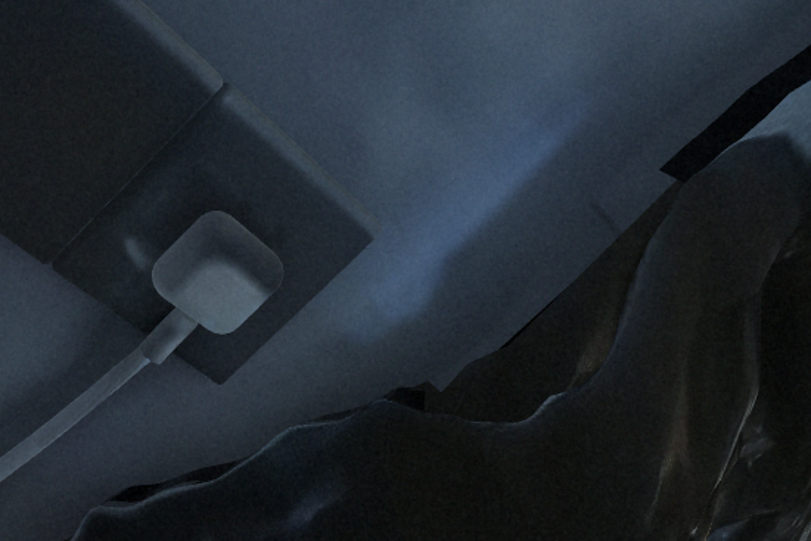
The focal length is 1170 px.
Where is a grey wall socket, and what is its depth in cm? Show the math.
Position in the image: (53, 155)
Endpoints: (32, 257), (203, 60)
Size in pixels = √((203 - 32)² + (257 - 60)²) = 261 px
True size ≈ 9.5 cm
Distance = focal length × true size / size in pixels = 1170 × 9.5 / 261 = 42.6 cm
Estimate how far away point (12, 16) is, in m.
0.377
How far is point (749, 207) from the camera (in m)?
0.469
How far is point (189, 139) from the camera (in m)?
0.420
